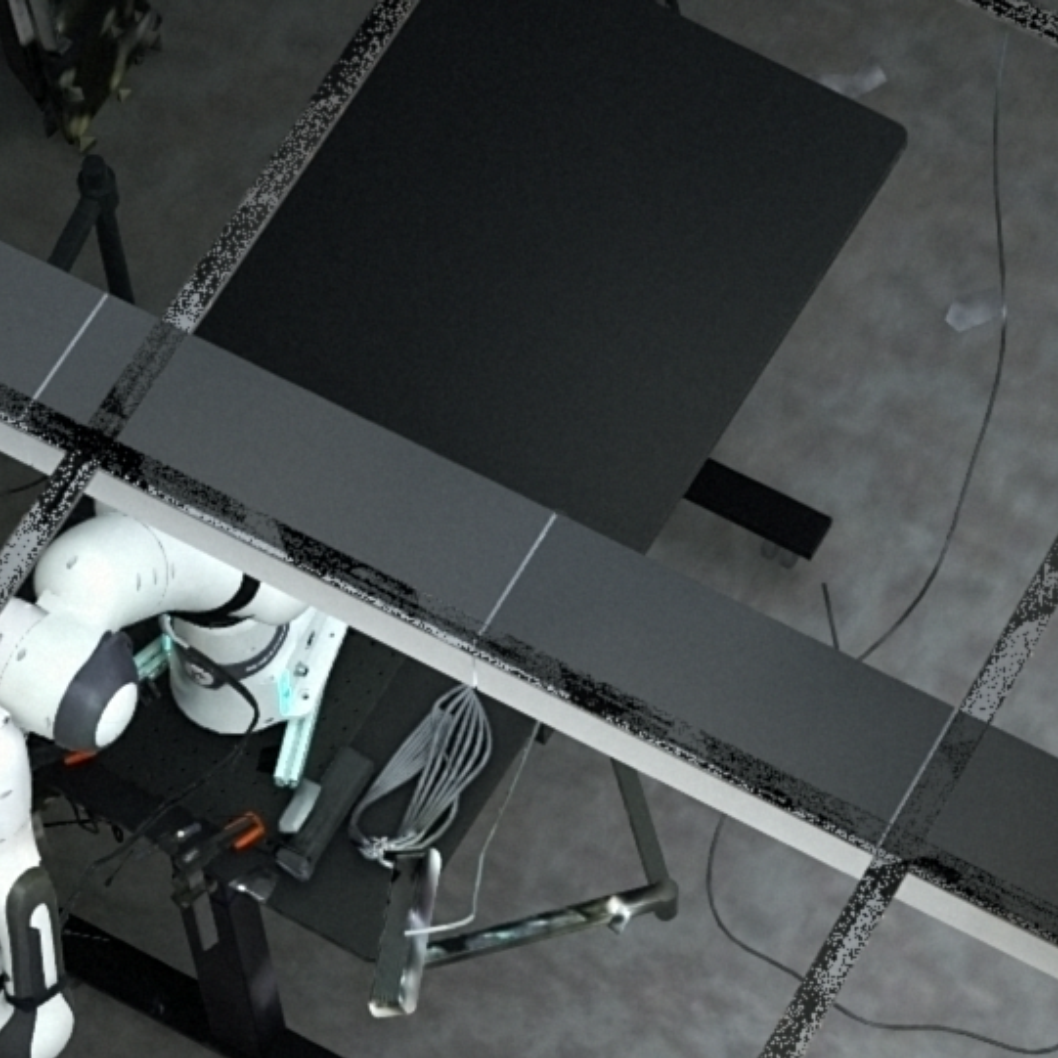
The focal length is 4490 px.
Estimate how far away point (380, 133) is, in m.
5.209
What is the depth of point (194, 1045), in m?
5.758
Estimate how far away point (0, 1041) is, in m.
4.459
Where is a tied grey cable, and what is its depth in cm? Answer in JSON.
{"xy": [415, 753], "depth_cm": 487.2}
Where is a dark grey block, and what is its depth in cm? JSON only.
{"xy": [339, 783], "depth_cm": 482.7}
